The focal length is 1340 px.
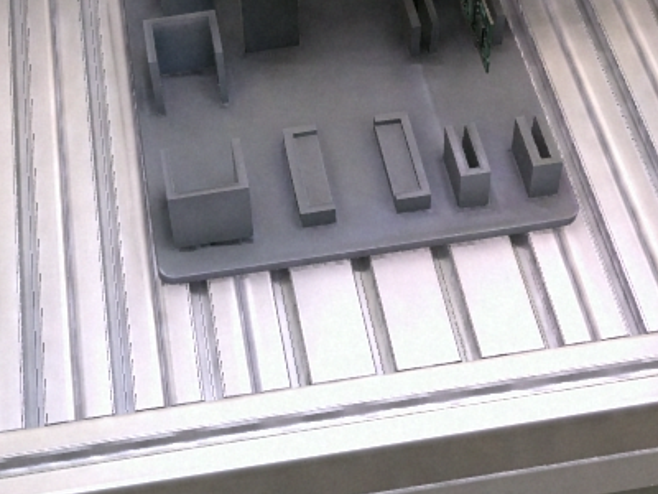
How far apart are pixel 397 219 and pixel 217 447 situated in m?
0.15

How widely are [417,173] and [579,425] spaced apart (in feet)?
0.48

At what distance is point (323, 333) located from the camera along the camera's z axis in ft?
2.05

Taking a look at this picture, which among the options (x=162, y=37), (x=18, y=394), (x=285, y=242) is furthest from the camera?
(x=162, y=37)

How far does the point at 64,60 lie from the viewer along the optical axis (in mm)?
742

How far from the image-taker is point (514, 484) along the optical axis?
0.63 m

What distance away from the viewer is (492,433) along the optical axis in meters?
0.59

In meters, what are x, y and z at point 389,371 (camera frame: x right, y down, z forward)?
(0.028, 0.058, 0.624)

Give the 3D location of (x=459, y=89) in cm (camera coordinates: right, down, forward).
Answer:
(7.0, -8.4, 71.3)

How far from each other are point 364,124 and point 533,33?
122mm

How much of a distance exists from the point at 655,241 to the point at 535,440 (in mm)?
124

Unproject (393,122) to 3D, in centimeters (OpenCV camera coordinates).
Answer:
(3.3, -6.4, 68.5)

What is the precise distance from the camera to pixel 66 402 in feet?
1.98

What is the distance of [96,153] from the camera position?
713mm

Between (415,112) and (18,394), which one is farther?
(415,112)

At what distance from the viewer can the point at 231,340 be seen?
0.62m

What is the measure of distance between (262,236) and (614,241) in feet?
0.57

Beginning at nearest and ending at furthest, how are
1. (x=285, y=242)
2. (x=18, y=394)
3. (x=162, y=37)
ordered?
(x=18, y=394)
(x=285, y=242)
(x=162, y=37)

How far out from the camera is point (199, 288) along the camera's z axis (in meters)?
0.66

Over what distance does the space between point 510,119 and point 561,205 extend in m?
0.06

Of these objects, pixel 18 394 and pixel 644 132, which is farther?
pixel 644 132

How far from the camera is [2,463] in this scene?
23.33 inches
